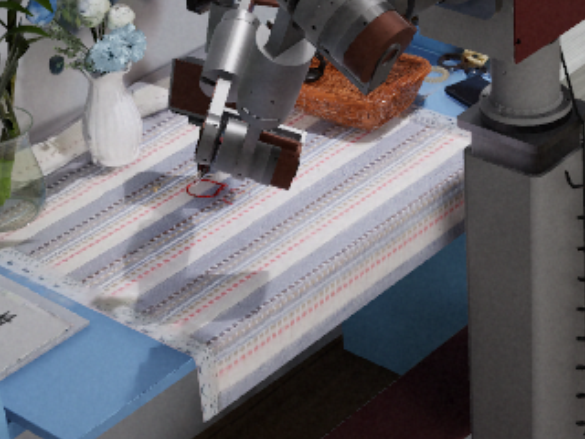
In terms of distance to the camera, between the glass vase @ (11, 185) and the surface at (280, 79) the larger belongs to the glass vase @ (11, 185).
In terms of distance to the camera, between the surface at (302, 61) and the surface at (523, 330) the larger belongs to the surface at (523, 330).
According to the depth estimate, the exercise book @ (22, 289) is 2.69 metres from the camera.
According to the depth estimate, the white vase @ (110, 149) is 2.96 metres from the camera.
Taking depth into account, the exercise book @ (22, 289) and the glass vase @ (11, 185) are 0.19 metres apart.
